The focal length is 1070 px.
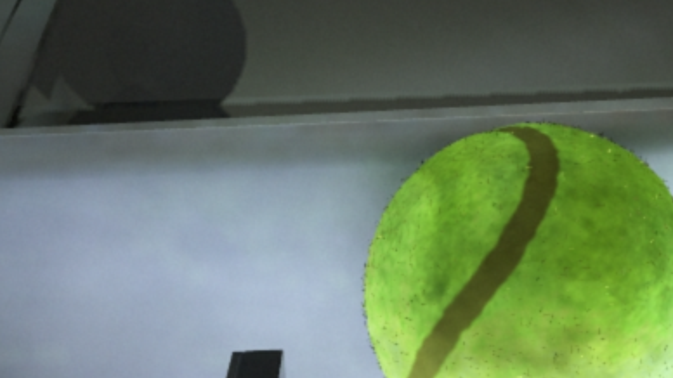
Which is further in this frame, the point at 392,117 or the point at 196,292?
the point at 392,117

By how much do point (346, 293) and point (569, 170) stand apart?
0.080 meters

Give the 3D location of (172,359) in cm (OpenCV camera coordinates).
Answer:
(-3.9, 4.1, 25.4)

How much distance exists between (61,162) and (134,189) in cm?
1.6

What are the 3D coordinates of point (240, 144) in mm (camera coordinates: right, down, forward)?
(-20, -9, 223)

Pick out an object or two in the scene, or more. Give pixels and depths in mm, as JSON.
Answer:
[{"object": "tennis ball", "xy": [477, 307], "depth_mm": 172}]

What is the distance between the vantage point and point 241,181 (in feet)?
0.737

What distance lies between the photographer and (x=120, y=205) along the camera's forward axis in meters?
0.228

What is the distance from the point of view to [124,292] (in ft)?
0.794

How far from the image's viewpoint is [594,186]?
0.175 metres

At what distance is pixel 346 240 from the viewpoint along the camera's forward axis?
0.768 ft

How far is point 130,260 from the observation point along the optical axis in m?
0.237

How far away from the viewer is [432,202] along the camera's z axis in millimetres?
182

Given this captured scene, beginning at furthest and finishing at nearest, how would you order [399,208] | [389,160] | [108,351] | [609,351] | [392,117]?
[392,117] → [108,351] → [389,160] → [399,208] → [609,351]

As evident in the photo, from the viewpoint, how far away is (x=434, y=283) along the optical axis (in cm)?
17.6

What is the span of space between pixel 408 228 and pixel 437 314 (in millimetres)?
17

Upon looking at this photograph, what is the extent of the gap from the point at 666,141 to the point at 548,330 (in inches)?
2.81
